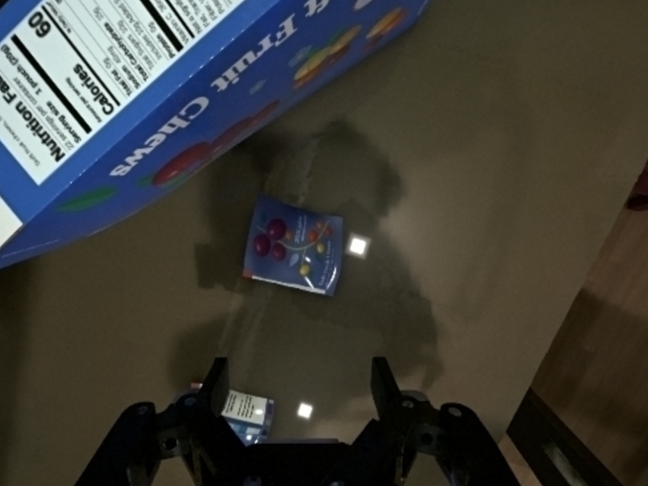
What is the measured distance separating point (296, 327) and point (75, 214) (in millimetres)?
204

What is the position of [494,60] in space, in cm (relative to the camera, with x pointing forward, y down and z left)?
(25.8, -13.4, -12.4)

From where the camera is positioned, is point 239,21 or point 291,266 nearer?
point 239,21

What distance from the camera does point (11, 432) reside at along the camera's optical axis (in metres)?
0.324

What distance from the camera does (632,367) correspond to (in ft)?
4.233

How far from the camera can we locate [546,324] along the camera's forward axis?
296 millimetres

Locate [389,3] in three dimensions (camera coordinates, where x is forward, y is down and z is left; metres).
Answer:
(0.173, -0.120, -0.032)

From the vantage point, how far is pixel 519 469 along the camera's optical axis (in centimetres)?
137.8

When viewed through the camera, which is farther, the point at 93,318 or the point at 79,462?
the point at 79,462

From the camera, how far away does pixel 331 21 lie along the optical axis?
0.141 meters

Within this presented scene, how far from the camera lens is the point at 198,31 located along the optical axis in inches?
3.94

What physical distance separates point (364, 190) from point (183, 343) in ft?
0.699

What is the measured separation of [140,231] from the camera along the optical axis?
0.932ft

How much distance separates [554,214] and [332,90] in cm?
20.0

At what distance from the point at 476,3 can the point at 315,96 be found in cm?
13.0

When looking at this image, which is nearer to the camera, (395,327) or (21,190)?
(21,190)

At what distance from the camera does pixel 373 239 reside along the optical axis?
0.284 m
